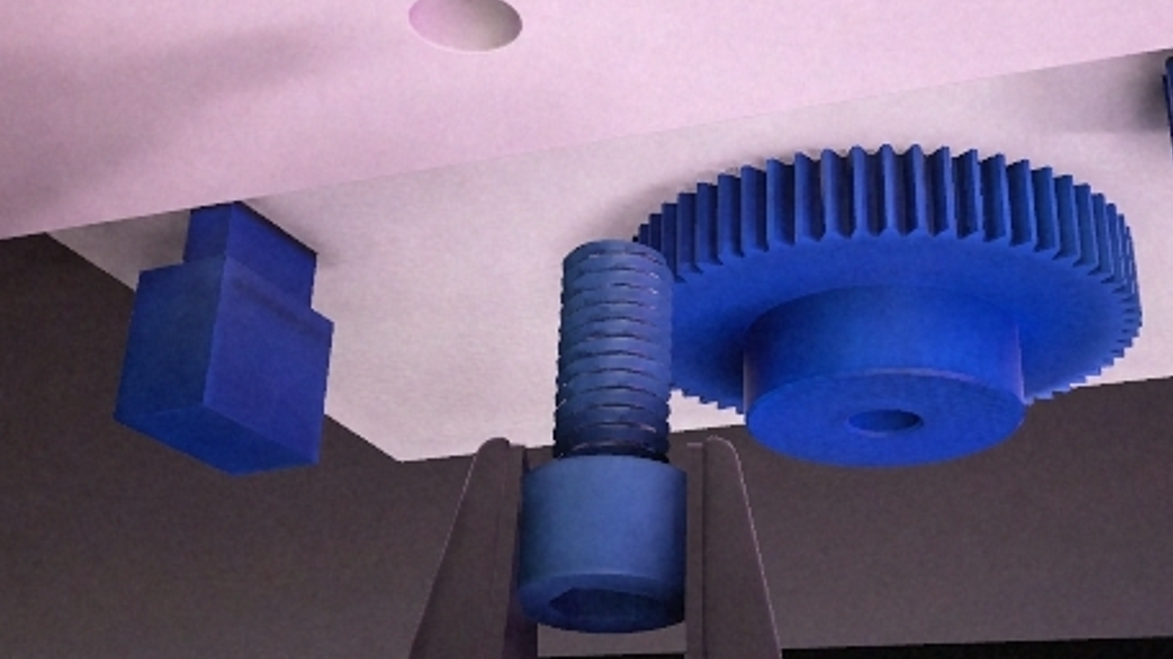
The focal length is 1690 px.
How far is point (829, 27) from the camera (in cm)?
13.8
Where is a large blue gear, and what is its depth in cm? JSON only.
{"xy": [904, 305], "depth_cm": 18.9}
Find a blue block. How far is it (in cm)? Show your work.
Position in the image: (240, 369)
Opposite edges: (211, 465), (254, 209)
Apparent size = sqrt((254 - 211)**2 + (465 - 209)**2) = 260 px
Actual size ~ 3.0 cm
Distance = focal length * actual size / apparent size = 1690 * 3.0 / 260 = 19.5 cm
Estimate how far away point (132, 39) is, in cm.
13.9
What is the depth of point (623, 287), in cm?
11.7
